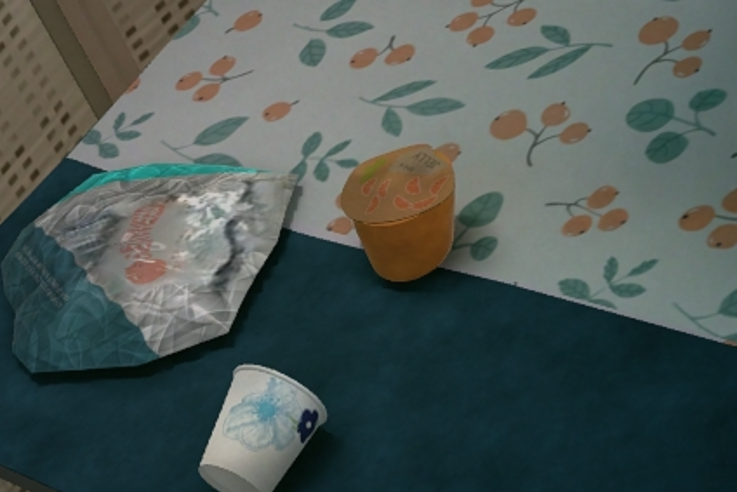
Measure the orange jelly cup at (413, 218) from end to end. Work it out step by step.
Actual span ≈ 8.8 cm
Edge pixels: (381, 154), (436, 265)
Apparent span = √((436 − 381)² + (265 − 154)²) = 124 px
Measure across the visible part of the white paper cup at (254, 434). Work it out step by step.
Actual span ≈ 5.4 cm
Edge pixels: (219, 417), (297, 456)
Apparent span = √((297 − 219)² + (456 − 417)²) = 87 px
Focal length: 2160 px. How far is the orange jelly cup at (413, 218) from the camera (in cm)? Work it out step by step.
Depth = focal length × actual span / apparent span = 2160 × 8.8 / 124 = 153.3 cm
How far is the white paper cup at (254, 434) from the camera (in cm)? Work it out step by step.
Depth = focal length × actual span / apparent span = 2160 × 5.4 / 87 = 134.1 cm
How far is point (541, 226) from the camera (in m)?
1.44
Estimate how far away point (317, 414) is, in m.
1.35
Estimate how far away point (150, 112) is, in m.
1.73
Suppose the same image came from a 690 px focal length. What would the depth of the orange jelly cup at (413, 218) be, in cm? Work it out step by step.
Depth = focal length × actual span / apparent span = 690 × 8.8 / 124 = 49.0 cm
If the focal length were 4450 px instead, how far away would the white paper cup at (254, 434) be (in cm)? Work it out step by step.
Depth = focal length × actual span / apparent span = 4450 × 5.4 / 87 = 276.2 cm
